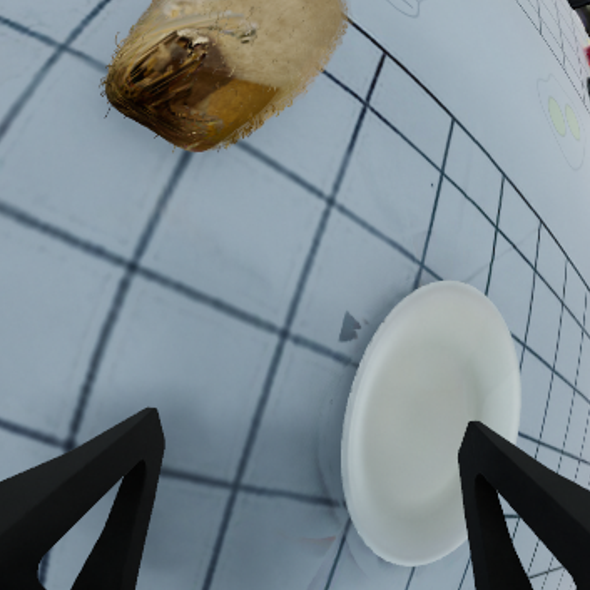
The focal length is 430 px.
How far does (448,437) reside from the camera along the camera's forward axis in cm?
23.1

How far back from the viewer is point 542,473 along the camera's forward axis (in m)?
0.069

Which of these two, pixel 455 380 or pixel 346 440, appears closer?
pixel 346 440

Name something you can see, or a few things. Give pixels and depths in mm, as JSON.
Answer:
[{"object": "white plate", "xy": [413, 490], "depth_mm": 212}]

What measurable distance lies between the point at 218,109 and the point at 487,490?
0.143 m

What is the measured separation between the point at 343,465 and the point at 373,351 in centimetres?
5.0

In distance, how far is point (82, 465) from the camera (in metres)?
0.070

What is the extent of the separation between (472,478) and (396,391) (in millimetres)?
113

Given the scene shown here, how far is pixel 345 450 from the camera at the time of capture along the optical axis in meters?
0.164

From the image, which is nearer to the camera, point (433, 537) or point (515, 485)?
point (515, 485)

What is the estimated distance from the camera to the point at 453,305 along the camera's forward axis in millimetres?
220

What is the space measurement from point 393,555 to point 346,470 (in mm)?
63

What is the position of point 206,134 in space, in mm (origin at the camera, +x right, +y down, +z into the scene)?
(-31, -56, 140)

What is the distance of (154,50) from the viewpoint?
0.123 meters

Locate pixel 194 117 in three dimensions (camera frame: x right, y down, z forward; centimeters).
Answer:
(-3.5, -6.1, 13.5)

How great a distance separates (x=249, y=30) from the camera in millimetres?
130

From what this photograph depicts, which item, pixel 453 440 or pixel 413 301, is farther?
pixel 453 440

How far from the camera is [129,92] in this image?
125mm
